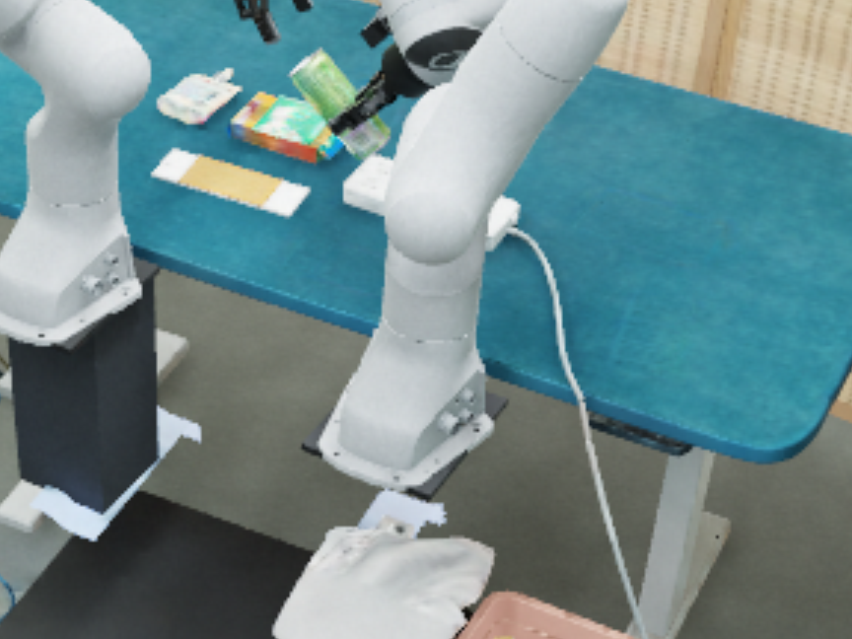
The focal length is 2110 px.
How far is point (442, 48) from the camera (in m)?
2.476
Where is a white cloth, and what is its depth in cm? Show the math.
Pixel: (374, 619)
Endpoints: (311, 560), (456, 632)
Size in pixels = sqrt((456 - 311)^2 + (632 - 560)^2) = 162 px
True size ≈ 22.3 cm
Distance = focal length * true size / size in pixels = 2110 * 22.3 / 162 = 290.5 cm
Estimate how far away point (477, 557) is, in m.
2.802
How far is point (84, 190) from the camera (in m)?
2.571
